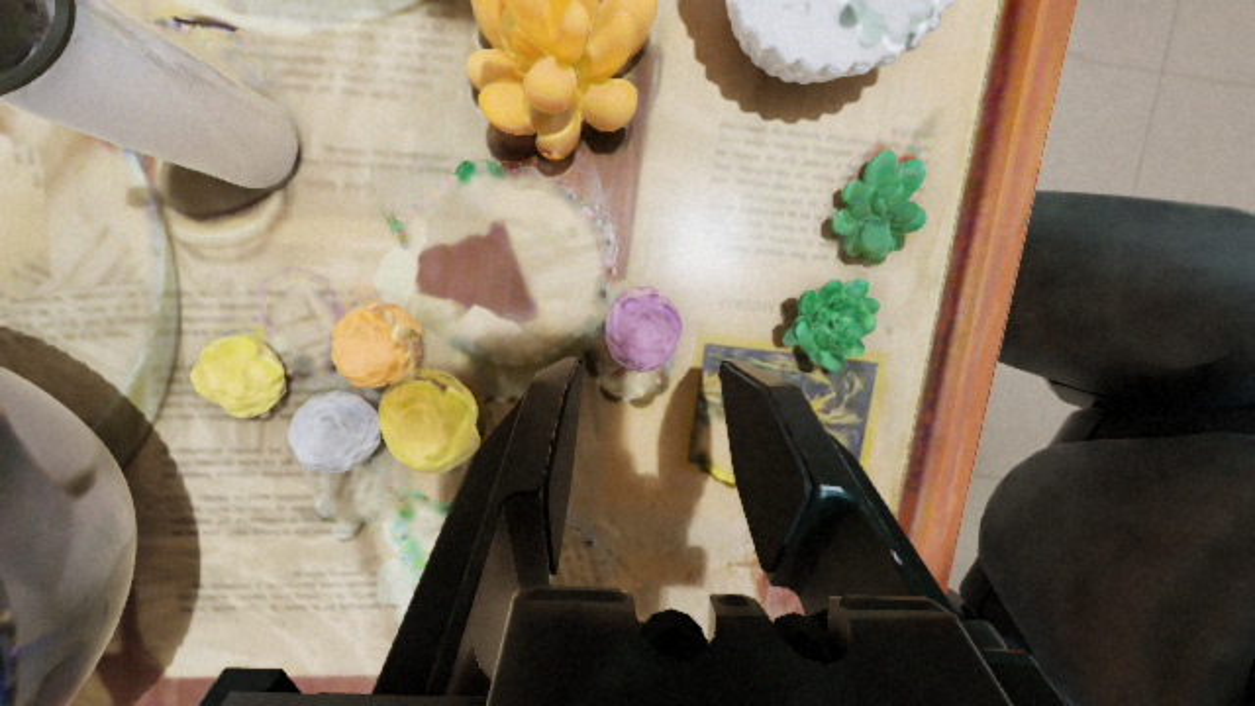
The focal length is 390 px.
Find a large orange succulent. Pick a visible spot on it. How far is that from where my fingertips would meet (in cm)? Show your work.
Where the fingertips would meet: pixel (656, 366), depth ≈ 11.0 cm
Large orange succulent: pixel (536, 77), depth ≈ 10.2 cm
Forward = object depth − fingertip depth = 10.2 − 11.0 = -0.8 cm
Right of the fingertips ≈ -3.2 cm
Down from the fingertips ≈ -7.7 cm
Distance = √(forward² + right² + down²) = √((-0.8)² + (-3.2)² + (-7.7)²) = 8.4 cm
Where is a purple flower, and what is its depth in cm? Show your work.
Location: (636, 324)
Opposite edges: (644, 286), (644, 372)
Apparent size = 372 − 286 = 86 px
True size ≈ 2.7 cm
Depth = focal length × true size / apparent size = 390 × 2.7 / 86 = 12.2 cm
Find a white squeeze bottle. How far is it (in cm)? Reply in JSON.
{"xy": [130, 75], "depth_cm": 8.1}
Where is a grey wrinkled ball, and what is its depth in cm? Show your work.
Location: (332, 424)
Opposite edges: (334, 390), (334, 472)
Apparent size = 472 − 390 = 82 px
True size ≈ 2.6 cm
Depth = focal length × true size / apparent size = 390 × 2.6 / 82 = 12.4 cm
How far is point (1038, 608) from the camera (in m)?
0.171
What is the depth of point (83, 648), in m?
0.101
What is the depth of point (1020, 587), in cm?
18.1
